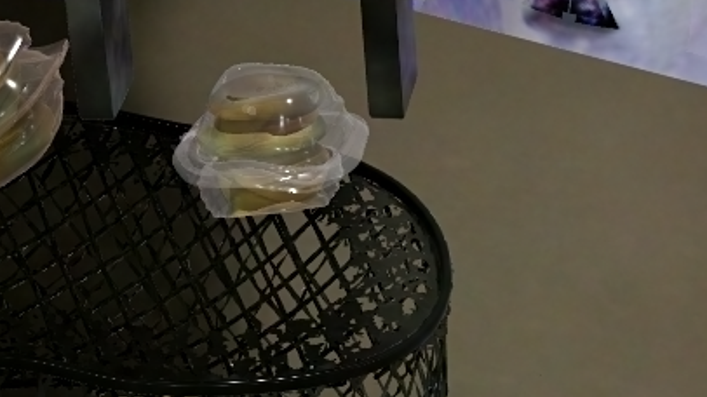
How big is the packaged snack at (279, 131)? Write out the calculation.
Actual span: about 4.0 cm
Endpoints: (214, 217), (323, 76)
Span in the image = sqrt((323 - 214)^2 + (217 - 76)^2) = 178 px
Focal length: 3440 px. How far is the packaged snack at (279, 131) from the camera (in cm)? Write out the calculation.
Distance from the camera = focal length * actual span / span in the image = 3440 * 4.0 / 178 = 77.3 cm
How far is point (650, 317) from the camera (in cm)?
96.8
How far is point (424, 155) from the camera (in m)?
1.029
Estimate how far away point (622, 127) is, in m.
1.054
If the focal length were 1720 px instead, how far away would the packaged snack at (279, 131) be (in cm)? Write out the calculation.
Distance from the camera = focal length * actual span / span in the image = 1720 * 4.0 / 178 = 38.7 cm
